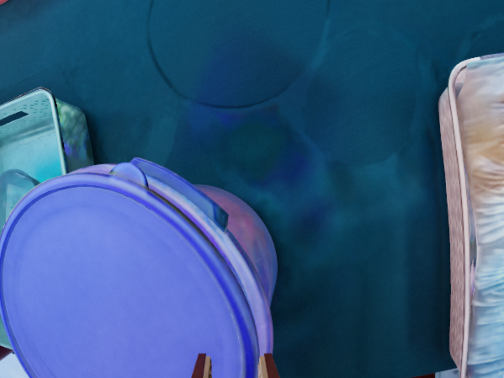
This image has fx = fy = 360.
Aligning the TCP with the spot at (203, 340) requires a shift to the left.
Straight-line range from the fingertips to the spot at (337, 27): 0.327 m.
The forward offset of the spot at (203, 340) from the gripper's fingertips along the gripper's axis is 0.036 m.
